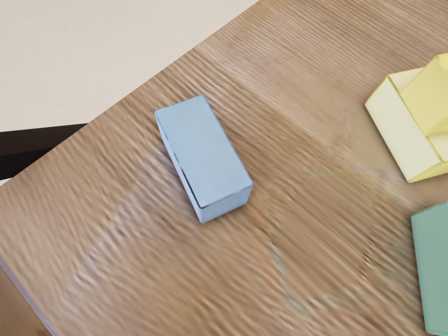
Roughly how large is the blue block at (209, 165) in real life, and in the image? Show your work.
Physical size ≈ 6.4 cm
Endpoints: (180, 101), (230, 210)
Size in pixels = √((230 − 180)² + (210 − 101)²) = 120 px
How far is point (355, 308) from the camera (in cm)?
14.6
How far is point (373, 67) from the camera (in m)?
0.212
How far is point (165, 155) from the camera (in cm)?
17.6
